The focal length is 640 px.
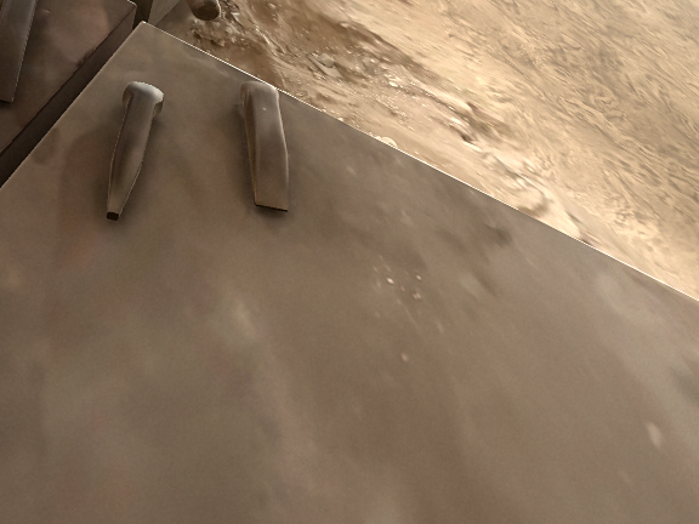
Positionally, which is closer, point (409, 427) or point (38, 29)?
point (409, 427)

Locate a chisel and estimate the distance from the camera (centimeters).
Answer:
(267,130), 42.2 centimeters

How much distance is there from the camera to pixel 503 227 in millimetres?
505

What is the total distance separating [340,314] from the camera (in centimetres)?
37.0

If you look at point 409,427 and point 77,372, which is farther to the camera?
point 409,427

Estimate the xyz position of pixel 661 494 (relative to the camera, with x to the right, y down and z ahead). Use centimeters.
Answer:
(18.9, 14.1, 38.8)

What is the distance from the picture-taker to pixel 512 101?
797 millimetres

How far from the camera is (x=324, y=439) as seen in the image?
31.2 centimetres

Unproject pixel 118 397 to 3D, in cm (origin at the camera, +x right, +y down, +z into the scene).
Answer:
(-10.1, 5.9, 28.1)

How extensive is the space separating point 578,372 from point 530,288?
0.233 feet

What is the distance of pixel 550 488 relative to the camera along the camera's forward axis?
35.3 centimetres

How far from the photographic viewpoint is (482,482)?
336 millimetres

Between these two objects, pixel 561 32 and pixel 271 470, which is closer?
pixel 271 470

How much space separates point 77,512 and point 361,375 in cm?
15.5

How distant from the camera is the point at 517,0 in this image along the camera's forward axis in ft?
3.48

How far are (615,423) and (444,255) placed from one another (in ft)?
0.51

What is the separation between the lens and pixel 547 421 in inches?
15.20

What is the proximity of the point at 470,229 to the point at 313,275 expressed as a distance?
0.16 metres
